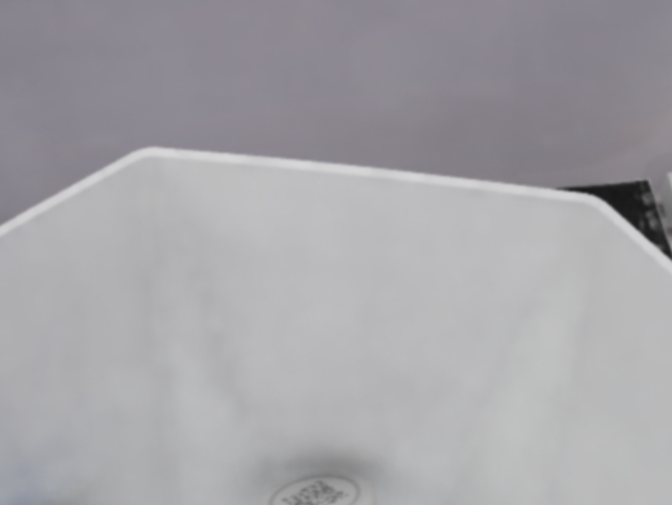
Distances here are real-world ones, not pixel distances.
### How far is the spot at pixel (189, 326) away from the spot at pixel (334, 422)?
5.2 centimetres.

### Are the camera and the spot at pixel (422, 342) less than 20 centimetres apart?
No.

### Could you work out the distance between the spot at pixel (314, 406) and the spot at pixel (552, 198)?
10.1 centimetres.

### Camera-to-spot at pixel (314, 406) range?
31.1 centimetres.

### Give me the range from the camera to the spot at pixel (39, 419).
27.7 centimetres.

### Depth of the spot at pixel (189, 326) from the viewer?
28.4 centimetres.

### Is the spot at pixel (552, 198) farther from the camera than the spot at pixel (334, 422), or is it the other way around?
The spot at pixel (334, 422).

